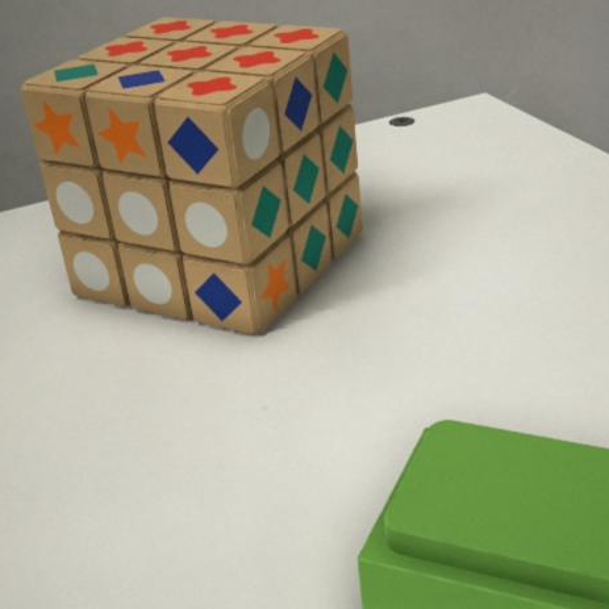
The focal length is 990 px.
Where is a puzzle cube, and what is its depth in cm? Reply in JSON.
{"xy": [157, 117], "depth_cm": 20.9}
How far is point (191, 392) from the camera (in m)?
0.212
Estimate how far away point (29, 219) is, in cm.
29.5
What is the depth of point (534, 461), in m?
0.149
